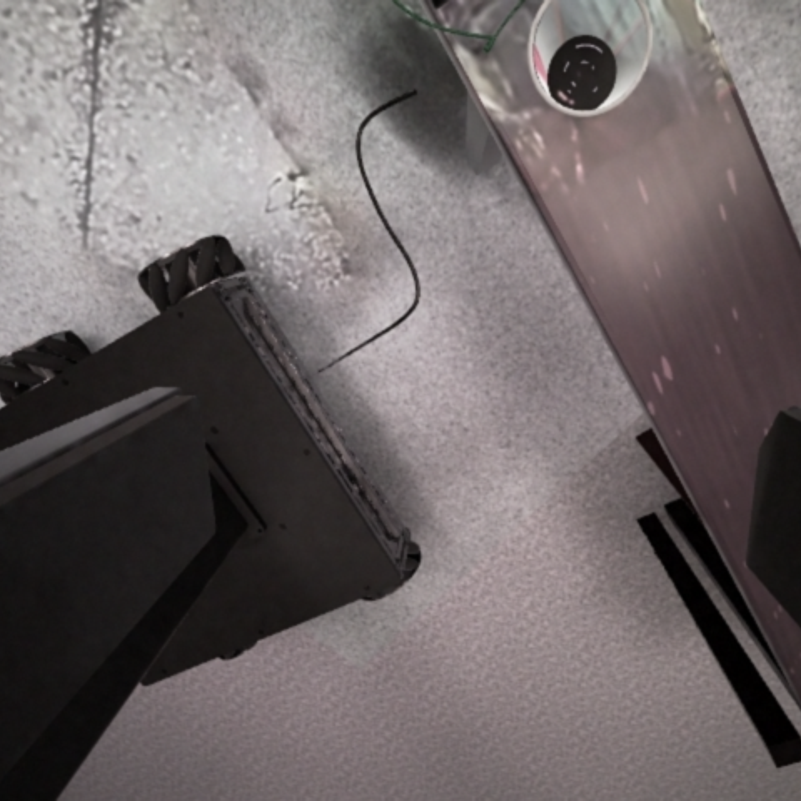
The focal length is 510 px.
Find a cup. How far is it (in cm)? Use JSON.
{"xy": [583, 70], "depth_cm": 35.6}
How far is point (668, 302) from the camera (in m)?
0.412
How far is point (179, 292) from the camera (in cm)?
80.1
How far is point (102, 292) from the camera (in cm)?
97.6
